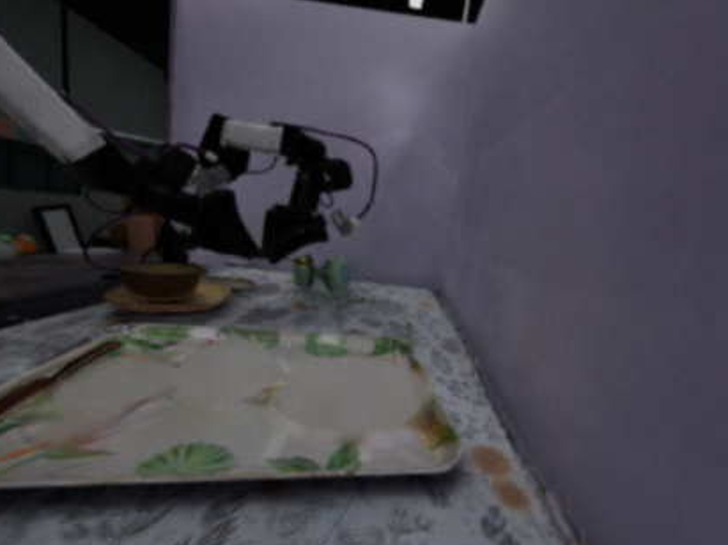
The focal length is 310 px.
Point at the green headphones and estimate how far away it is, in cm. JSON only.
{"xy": [339, 280], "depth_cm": 89.3}
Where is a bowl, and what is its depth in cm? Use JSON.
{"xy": [156, 287], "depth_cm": 55.0}
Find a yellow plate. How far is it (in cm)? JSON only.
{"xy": [216, 292], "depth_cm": 69.7}
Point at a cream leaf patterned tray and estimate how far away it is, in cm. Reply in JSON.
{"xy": [73, 425], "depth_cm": 27.8}
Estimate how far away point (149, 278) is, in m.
0.540
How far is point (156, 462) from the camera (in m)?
0.250
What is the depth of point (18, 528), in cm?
19.6
